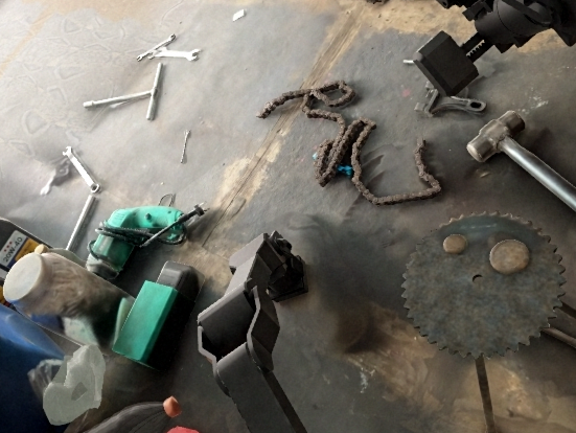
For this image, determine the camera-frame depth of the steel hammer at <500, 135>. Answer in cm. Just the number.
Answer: 94.5
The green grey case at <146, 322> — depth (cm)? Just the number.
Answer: 106.9
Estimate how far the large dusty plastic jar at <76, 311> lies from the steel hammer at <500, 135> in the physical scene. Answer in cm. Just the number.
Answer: 75.9
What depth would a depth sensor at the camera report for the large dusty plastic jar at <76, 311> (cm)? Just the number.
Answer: 106.3
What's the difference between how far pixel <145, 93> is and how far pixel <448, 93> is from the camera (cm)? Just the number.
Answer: 90.4
